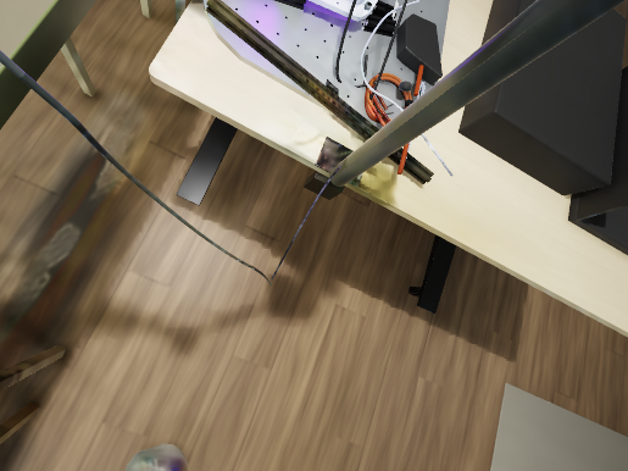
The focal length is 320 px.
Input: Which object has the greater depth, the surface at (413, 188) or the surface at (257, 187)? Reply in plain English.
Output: That would be the surface at (257, 187).
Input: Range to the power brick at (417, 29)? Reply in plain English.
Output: 0.622 metres from the camera.
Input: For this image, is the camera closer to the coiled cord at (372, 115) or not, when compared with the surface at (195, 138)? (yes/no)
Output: yes
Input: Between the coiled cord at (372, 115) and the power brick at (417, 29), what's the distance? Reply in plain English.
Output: About 0.207 metres.
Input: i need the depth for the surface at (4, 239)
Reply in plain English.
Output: Maybe 0.926 metres.
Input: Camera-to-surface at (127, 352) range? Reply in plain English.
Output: About 1.013 metres from the camera.
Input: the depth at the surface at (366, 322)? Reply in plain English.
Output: It's about 1.351 metres away.
